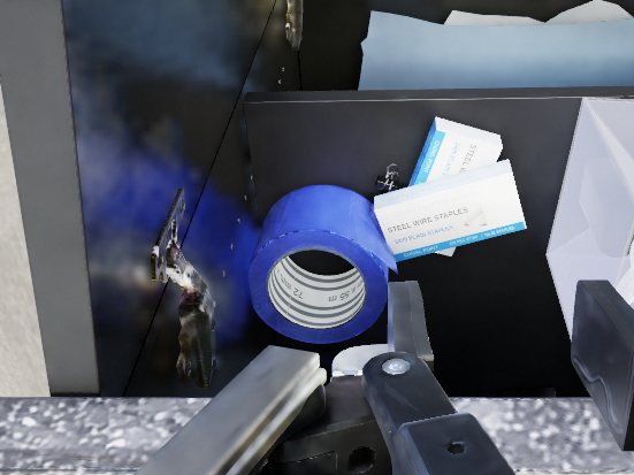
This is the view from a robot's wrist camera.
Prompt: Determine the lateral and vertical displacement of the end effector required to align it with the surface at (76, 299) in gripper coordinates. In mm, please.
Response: 128 mm to the left and 28 mm down

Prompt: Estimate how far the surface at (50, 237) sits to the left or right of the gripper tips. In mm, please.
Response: 130 mm to the left

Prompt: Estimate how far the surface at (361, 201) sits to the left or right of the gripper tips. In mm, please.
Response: 34 mm to the left

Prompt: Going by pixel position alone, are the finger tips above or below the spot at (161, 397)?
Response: above

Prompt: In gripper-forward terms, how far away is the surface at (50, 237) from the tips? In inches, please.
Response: 2.5 in

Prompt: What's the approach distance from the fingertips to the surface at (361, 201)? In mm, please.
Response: 429 mm

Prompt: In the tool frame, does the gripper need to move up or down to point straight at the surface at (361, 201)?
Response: down

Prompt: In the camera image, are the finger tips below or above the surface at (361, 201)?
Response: below

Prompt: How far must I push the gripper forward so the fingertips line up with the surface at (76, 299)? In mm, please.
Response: 70 mm

